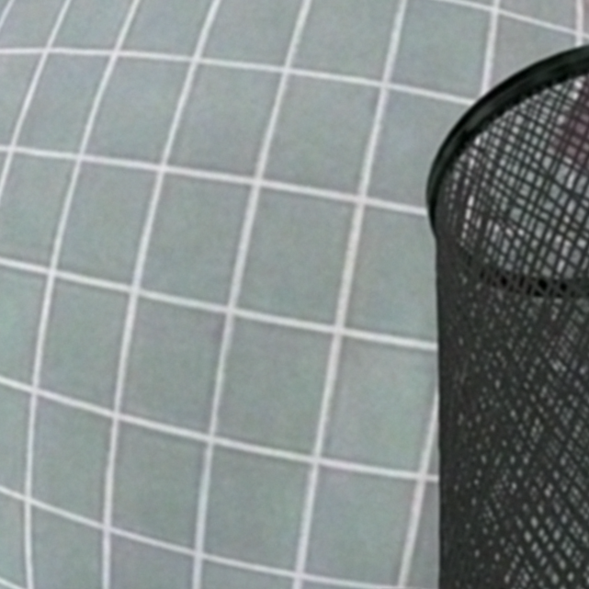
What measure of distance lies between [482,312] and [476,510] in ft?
0.091

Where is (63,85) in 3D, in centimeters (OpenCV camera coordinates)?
(-10.5, -8.9, 20.6)

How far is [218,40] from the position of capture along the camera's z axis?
199mm

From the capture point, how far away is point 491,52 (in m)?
0.186

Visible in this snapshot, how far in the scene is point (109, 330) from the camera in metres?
0.195

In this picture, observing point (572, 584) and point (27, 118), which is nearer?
point (572, 584)

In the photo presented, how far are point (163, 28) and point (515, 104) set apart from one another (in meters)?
0.176

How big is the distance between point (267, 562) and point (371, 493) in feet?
0.159

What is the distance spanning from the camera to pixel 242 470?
185 mm

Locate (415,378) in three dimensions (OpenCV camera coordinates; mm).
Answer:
(42, 30, 180)

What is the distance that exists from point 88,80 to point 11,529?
194mm

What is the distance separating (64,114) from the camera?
0.205 meters

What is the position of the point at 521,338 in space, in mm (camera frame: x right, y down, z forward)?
(57, 11, 125)

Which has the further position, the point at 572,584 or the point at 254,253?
the point at 254,253

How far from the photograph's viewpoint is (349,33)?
19.3 cm

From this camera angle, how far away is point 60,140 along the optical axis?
0.204m

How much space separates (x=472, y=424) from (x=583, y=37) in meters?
0.198

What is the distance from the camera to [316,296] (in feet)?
0.612

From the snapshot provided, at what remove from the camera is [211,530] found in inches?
7.28

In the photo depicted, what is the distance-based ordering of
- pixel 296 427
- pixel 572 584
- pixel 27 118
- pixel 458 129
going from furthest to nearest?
pixel 27 118
pixel 296 427
pixel 458 129
pixel 572 584

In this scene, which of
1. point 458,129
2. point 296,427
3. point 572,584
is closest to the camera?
point 572,584

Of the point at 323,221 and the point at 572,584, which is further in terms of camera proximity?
the point at 323,221

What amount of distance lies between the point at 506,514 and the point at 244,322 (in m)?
0.142
